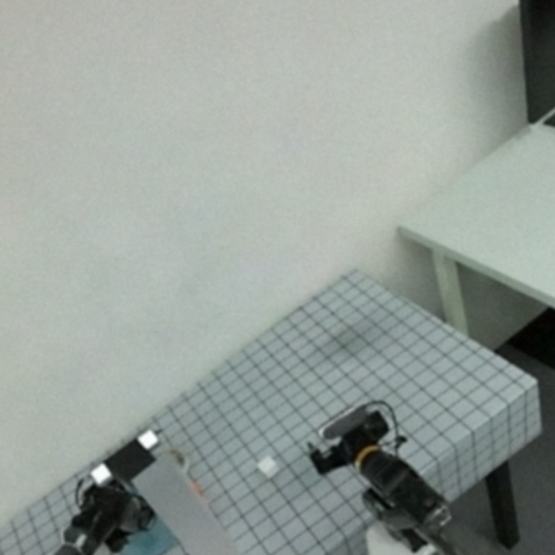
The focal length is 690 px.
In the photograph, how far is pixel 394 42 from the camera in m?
1.66

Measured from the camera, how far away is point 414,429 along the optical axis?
1421mm

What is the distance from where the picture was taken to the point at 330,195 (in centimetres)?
173.4

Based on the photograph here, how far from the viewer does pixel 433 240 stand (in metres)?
1.78

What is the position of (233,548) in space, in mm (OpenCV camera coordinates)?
(-55, 347, 839)

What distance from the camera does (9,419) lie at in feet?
4.83

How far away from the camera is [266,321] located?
178.3cm

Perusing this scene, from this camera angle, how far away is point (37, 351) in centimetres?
145.0

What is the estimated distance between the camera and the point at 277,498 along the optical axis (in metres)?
1.40

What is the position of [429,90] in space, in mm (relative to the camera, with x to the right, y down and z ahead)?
(360, -435, 1778)

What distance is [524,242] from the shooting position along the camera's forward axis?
1.67 m

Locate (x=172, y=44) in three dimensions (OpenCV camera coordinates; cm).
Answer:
(-20.2, -42.8, 137.4)
